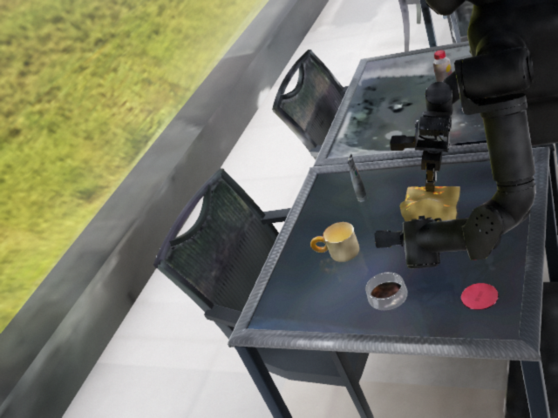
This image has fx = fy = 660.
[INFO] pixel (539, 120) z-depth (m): 1.5
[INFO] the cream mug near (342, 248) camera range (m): 1.9
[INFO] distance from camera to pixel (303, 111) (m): 2.8
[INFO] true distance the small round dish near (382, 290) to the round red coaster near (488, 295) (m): 0.3
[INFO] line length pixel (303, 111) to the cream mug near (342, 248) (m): 1.0
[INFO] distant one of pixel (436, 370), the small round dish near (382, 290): pixel (436, 370)
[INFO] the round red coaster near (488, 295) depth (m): 1.7
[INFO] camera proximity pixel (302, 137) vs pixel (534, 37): pixel (534, 37)
